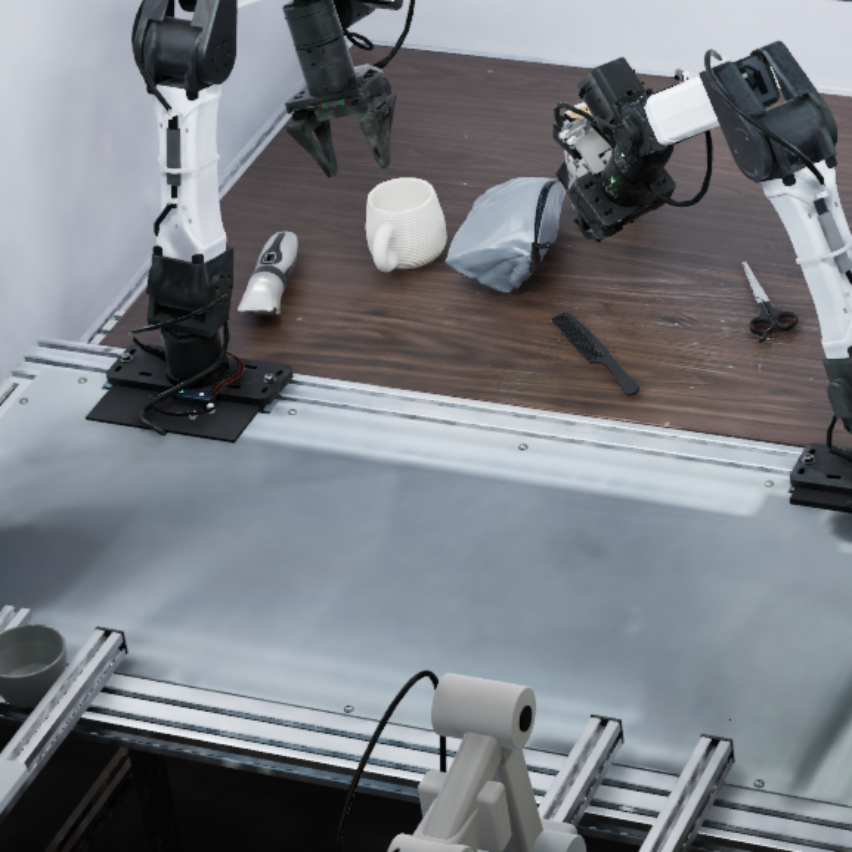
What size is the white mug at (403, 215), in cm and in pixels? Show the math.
Physical span ≈ 10.9 cm
Endpoints: (399, 178), (410, 268)
Span in the image = √((410 - 399)² + (268 - 178)²) = 91 px
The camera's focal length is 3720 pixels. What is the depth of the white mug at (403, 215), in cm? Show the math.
Distance = focal length · physical span / span in the image = 3720 · 10.9 / 91 = 445.6 cm
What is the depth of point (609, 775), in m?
3.476
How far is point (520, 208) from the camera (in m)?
4.167
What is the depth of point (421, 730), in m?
3.560
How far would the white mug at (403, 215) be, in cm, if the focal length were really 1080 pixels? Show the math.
Distance = focal length · physical span / span in the image = 1080 · 10.9 / 91 = 129.4 cm
